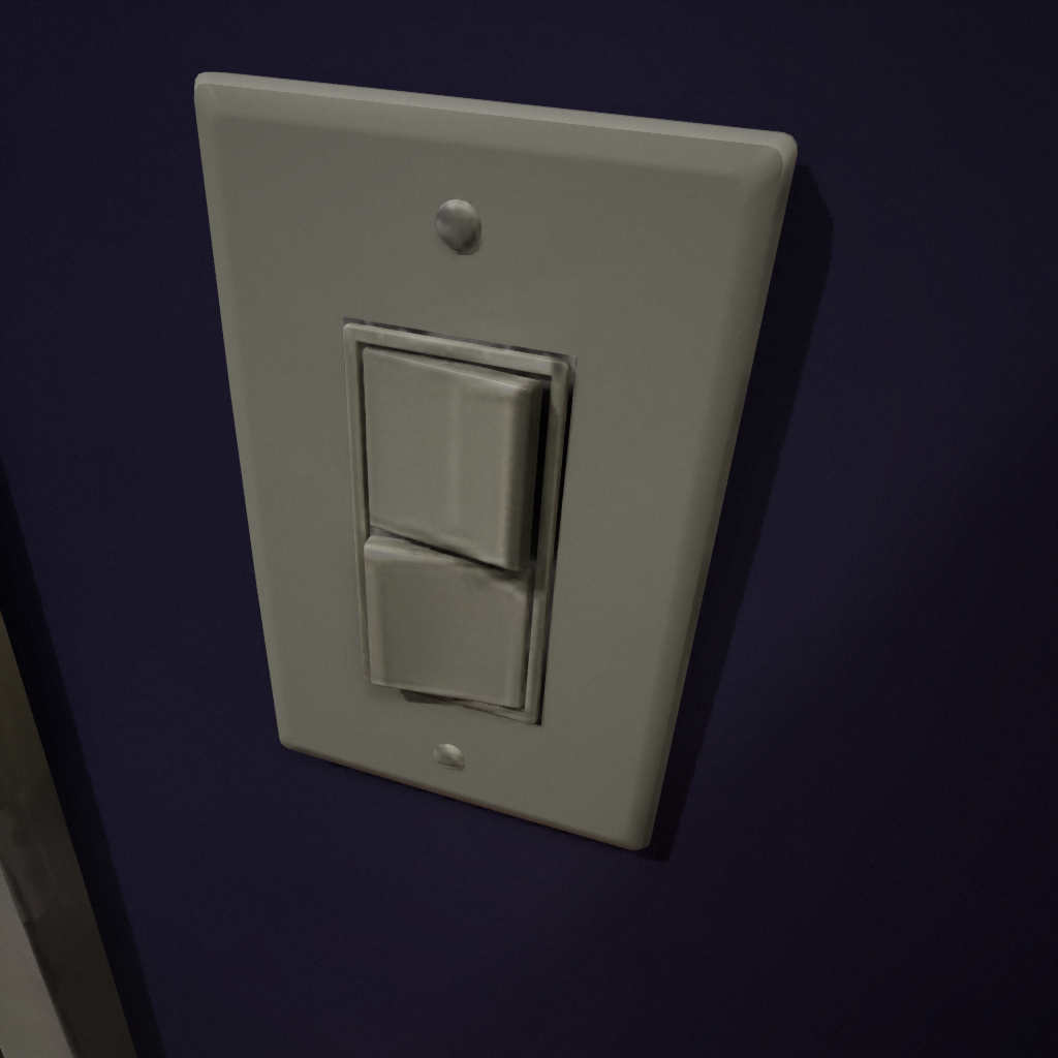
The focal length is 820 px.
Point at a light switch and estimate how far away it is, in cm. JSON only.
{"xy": [531, 220], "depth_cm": 10.3}
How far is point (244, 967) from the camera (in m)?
0.236
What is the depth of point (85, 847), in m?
0.231
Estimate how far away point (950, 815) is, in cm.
13.9
